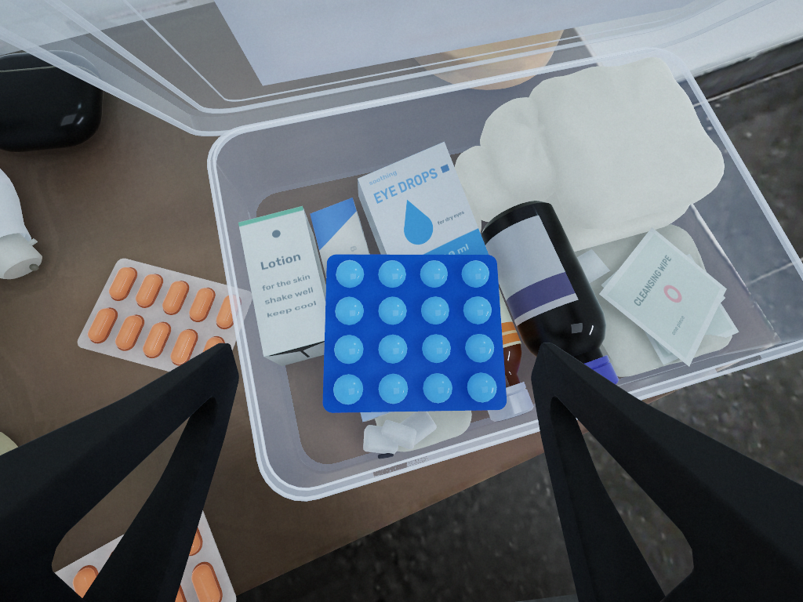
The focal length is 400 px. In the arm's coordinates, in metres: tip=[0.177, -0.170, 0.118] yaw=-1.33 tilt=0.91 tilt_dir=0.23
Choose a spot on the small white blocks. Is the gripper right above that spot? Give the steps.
Small white blocks: pixel (411, 433)
Spot straight below the gripper: (385, 376)
Error right in the image ≈ 0.011 m
Error up in the image ≈ -0.021 m
Image right, in the arm's axes = (cos(yaw), sin(yaw)) = (cos(-1.33), sin(-1.33)) = (0.238, -0.971)
Image up, in the arm's axes = (-sin(yaw), cos(yaw)) = (0.971, 0.238)
Move = error right × image right + error up × image up = 0.011 × (0.238, -0.971) + (-0.021) × (0.971, 0.238) = (-0.018, -0.016) m
Target = tip + move = (0.177, -0.170) + (-0.018, -0.016) = (0.159, -0.186) m
Length of the move = √((-0.018)² + (-0.016)²) = 0.024 m
Lined up (within 0.02 m)? 0.024 ≥ 0.02, so no
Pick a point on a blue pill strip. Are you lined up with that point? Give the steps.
Blue pill strip: pixel (451, 306)
Spot straight below the gripper: (385, 376)
Error right in the image ≈ 0.027 m
Error up in the image ≈ 0.030 m
Image right, in the arm's axes = (cos(yaw), sin(yaw)) = (cos(-1.33), sin(-1.33)) = (0.238, -0.971)
Image up, in the arm's axes = (-sin(yaw), cos(yaw)) = (0.971, 0.238)
Move = error right × image right + error up × image up = 0.027 × (0.238, -0.971) + 0.030 × (0.971, 0.238) = (0.036, -0.019) m
Target = tip + move = (0.177, -0.170) + (0.036, -0.019) = (0.213, -0.189) m
Length of the move = √(0.036² + (-0.019)²) = 0.041 m
Lined up (within 0.02 m)? 0.041 ≥ 0.02, so no
